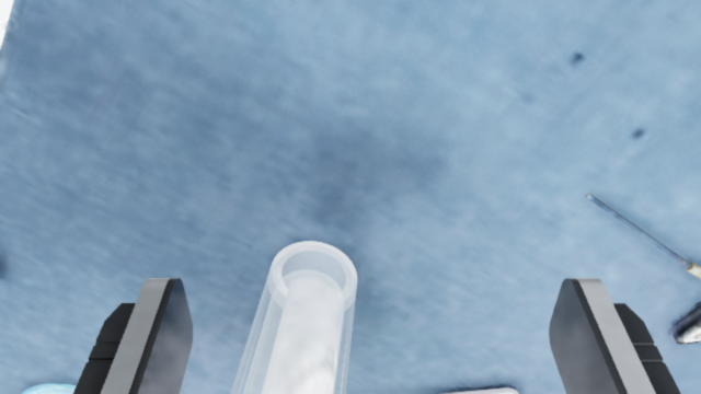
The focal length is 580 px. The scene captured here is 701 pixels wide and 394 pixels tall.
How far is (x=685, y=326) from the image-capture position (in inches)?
15.56

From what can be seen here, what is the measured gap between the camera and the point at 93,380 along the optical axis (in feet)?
0.361

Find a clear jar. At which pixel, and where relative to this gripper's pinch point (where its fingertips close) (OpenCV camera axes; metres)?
(301,331), offset (-0.032, 0.054, 0.186)

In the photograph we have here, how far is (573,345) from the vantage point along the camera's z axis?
12.4 centimetres

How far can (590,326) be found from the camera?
11.5 centimetres

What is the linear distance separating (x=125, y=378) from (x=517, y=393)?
39.8 cm

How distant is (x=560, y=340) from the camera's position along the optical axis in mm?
132

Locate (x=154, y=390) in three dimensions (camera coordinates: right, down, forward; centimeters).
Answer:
(-3.8, 3.7, 11.2)

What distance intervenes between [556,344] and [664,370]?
0.026m

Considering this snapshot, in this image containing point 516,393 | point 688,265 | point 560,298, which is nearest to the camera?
point 560,298

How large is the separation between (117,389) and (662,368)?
0.102 metres

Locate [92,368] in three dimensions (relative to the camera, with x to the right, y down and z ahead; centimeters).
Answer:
(-5.0, 3.3, 11.2)

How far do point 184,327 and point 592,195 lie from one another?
295 mm

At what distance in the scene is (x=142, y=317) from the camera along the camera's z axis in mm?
117

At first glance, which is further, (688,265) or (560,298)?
(688,265)

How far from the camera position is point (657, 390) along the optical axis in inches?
4.27

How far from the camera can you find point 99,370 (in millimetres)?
112

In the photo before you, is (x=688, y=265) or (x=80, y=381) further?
(x=688, y=265)
